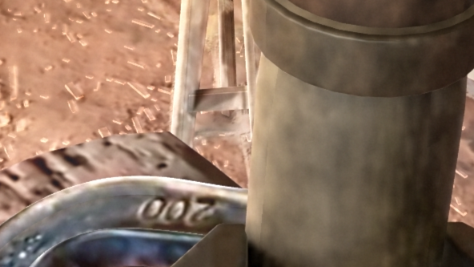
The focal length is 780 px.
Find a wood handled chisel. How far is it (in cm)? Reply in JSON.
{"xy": [369, 45], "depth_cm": 7.2}
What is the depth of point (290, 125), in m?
0.084
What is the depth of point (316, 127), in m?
0.082
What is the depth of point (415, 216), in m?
0.089
